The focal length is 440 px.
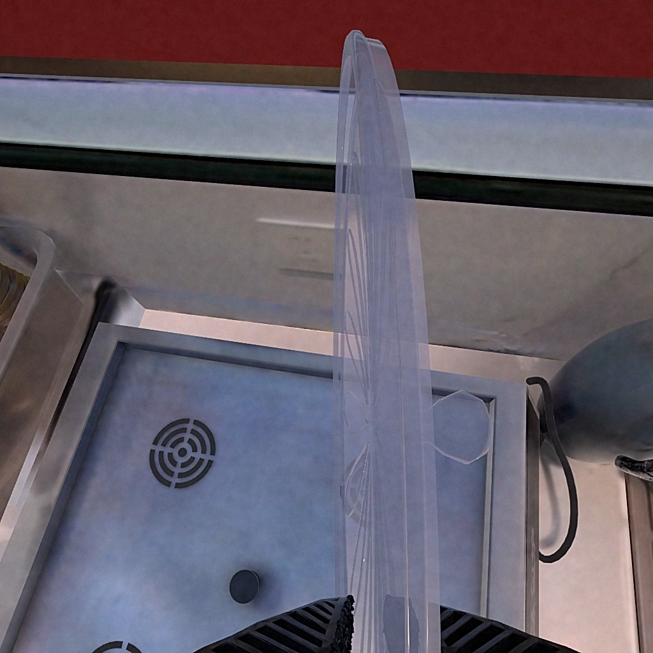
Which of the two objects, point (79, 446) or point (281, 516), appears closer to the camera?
point (281, 516)

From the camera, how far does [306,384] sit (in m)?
0.486

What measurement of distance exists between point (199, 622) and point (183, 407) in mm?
206

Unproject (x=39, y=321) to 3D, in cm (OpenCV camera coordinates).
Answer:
(-32.5, -0.5, 49.5)

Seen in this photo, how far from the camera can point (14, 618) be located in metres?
0.410

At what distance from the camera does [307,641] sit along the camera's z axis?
6.5cm

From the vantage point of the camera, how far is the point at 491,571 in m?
0.386

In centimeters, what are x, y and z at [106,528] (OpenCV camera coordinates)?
(-22.3, 20.6, 44.5)

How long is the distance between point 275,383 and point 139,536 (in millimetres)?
203

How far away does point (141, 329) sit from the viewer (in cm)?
51.2

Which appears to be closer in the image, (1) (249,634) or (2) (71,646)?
(1) (249,634)

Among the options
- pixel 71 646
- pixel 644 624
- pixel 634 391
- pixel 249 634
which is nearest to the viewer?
pixel 249 634

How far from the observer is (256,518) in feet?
1.431

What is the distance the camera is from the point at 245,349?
1.607ft

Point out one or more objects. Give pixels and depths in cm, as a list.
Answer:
- black power cord [571, 481]: 48.3 cm
- clear lid [392, 333]: 5.7 cm

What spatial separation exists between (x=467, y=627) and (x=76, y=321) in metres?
0.605

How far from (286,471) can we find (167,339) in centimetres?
20.2

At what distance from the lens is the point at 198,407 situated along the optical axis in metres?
0.486
